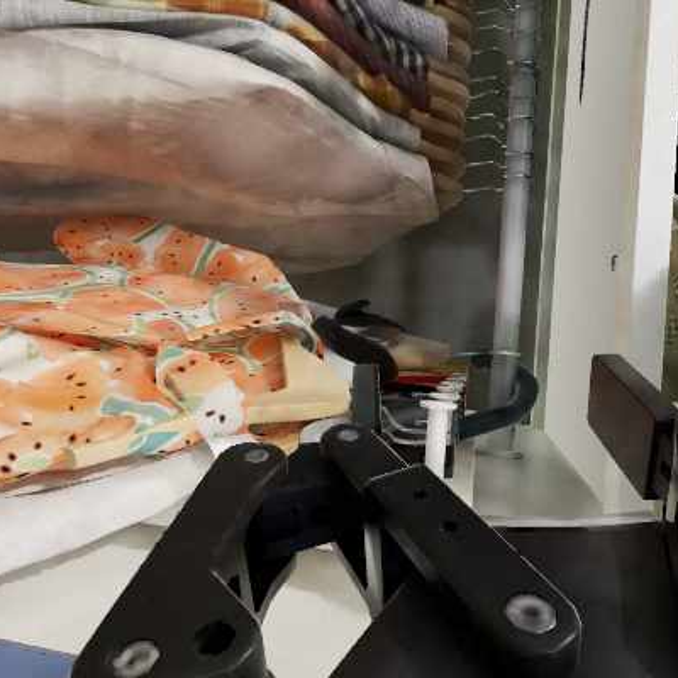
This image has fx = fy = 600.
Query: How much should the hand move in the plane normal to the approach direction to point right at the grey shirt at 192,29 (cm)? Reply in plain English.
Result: The alignment correction needed for the grey shirt at 192,29 in the end effector's frame is 16.6 cm to the left and 13.5 cm up.
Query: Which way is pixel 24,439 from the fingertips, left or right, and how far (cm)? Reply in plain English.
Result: The side-to-side move that centers the gripper on pixel 24,439 is 21.4 cm to the left.
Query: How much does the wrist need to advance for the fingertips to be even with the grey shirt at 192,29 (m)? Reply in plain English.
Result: Counting only the direction the gripper points, the grey shirt at 192,29 is ahead of the jaw tips by 0.356 m.
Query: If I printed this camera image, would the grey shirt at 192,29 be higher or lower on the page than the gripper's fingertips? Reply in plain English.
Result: The grey shirt at 192,29 is higher in the camera image.
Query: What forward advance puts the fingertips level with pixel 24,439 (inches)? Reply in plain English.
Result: Looking down the gripper's axis, the fingertips are behind pixel 24,439 by 4.7 in.
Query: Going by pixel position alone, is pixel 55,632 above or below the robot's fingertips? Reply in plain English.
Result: Pixel 55,632 appears below the robot's fingertips in the picture.
